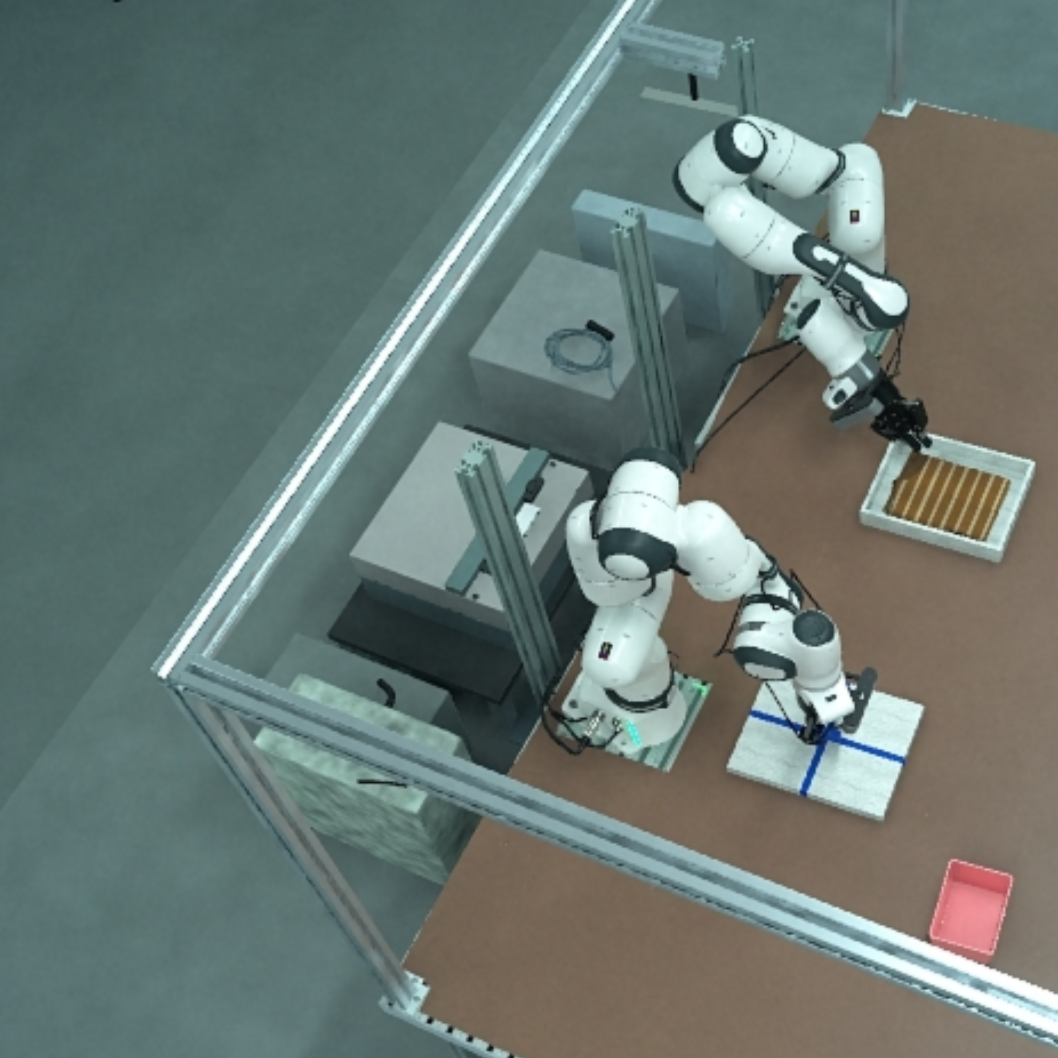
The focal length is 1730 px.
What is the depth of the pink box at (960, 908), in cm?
304.1
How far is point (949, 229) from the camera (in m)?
3.85
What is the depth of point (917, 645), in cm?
326.8
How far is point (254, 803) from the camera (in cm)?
234.7
